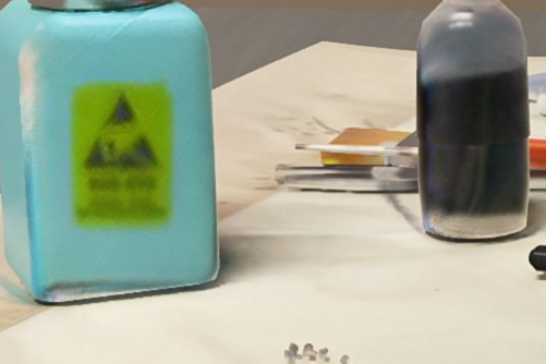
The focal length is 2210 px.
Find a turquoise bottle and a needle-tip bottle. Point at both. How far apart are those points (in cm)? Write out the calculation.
Turquoise bottle: pixel (67, 168), depth: about 62.8 cm
Needle-tip bottle: pixel (494, 110), depth: about 68.4 cm
Gap across the image: about 12.5 cm
Depth gap = 68.4 - 62.8 = 5.6 cm
Distance = sqrt(gap across the image^2 + depth gap^2) = sqrt(12.5^2 + 5.6^2) = 13.7 cm
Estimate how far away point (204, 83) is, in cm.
64.0
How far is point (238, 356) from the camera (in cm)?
58.4
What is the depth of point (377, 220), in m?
0.724
